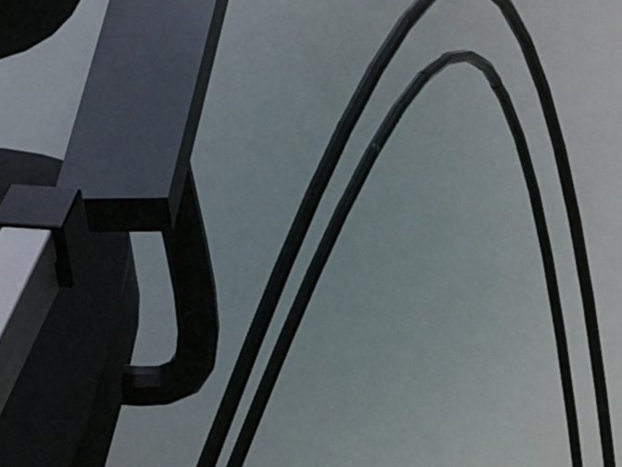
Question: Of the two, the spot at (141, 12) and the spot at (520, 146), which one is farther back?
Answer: the spot at (141, 12)

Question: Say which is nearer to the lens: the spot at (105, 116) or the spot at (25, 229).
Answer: the spot at (25, 229)

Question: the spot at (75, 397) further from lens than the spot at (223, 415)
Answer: yes

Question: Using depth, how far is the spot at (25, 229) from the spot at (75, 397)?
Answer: about 1.7 feet

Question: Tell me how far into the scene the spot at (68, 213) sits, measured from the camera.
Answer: about 6.4 feet

